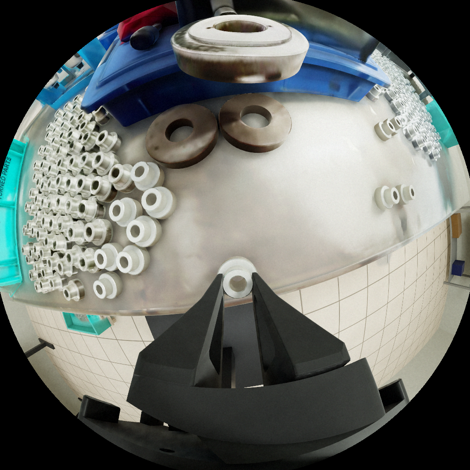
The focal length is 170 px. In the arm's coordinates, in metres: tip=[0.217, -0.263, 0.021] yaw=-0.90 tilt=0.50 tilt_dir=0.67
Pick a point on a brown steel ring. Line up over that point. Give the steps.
Brown steel ring: pixel (155, 145)
Going straight down, the gripper lands at: (236, 267)
Gap right in the image ≈ -0.076 m
Gap up in the image ≈ 0.120 m
Image right, in the arm's axes = (cos(yaw), sin(yaw)) = (cos(-0.90), sin(-0.90)) = (0.622, -0.783)
Image up, in the arm's axes = (-sin(yaw), cos(yaw)) = (0.783, 0.622)
Move = gap right × image right + gap up × image up = -0.076 × (0.622, -0.783) + 0.120 × (0.783, 0.622) = (0.047, 0.134) m
Goal = tip + move = (0.217, -0.263) + (0.047, 0.134) = (0.264, -0.129) m
Length of the move = √(0.047² + 0.134²) = 0.142 m
Lined up before moving (within 0.02 m)? 0.142 ≥ 0.02, so no
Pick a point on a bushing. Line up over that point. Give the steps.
Bushing: pixel (101, 191)
Going straight down, the gripper lands at: (236, 267)
Gap right in the image ≈ -0.134 m
Gap up in the image ≈ 0.078 m
Image right, in the arm's axes = (cos(yaw), sin(yaw)) = (cos(-0.90), sin(-0.90)) = (0.622, -0.783)
Image up, in the arm's axes = (-sin(yaw), cos(yaw)) = (0.783, 0.622)
Move = gap right × image right + gap up × image up = -0.134 × (0.622, -0.783) + 0.078 × (0.783, 0.622) = (-0.022, 0.153) m
Goal = tip + move = (0.217, -0.263) + (-0.022, 0.153) = (0.195, -0.110) m
Length of the move = √((-0.022)² + 0.153²) = 0.155 m
Lined up before moving (within 0.02 m)? 0.155 ≥ 0.02, so no
